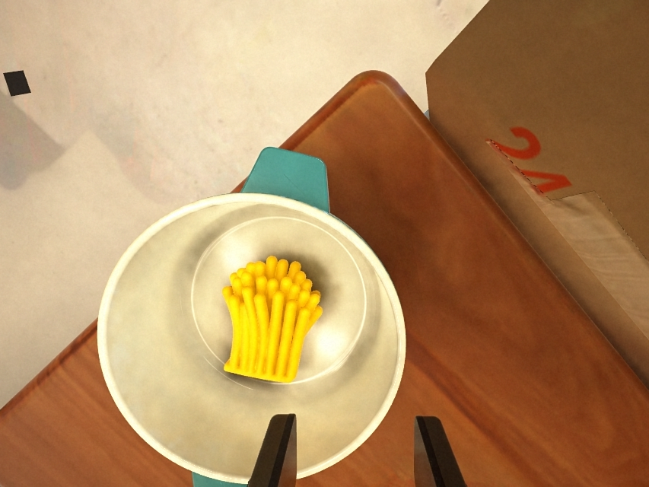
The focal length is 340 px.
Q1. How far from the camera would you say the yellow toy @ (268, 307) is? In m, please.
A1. 0.176m

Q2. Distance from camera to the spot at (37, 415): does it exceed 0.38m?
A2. no

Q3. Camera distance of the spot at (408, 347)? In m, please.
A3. 0.198m

